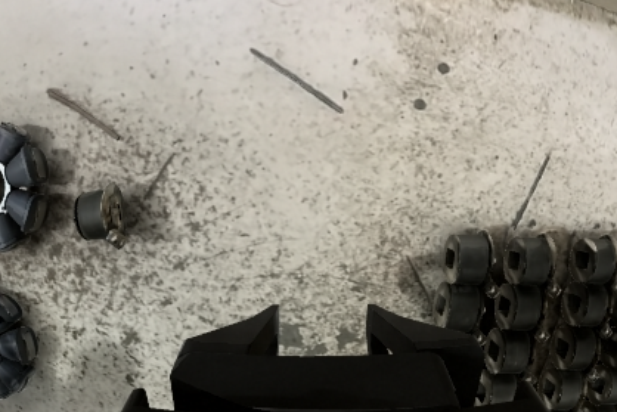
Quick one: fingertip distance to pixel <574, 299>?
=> 188 millimetres
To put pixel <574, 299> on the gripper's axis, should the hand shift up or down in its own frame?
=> down
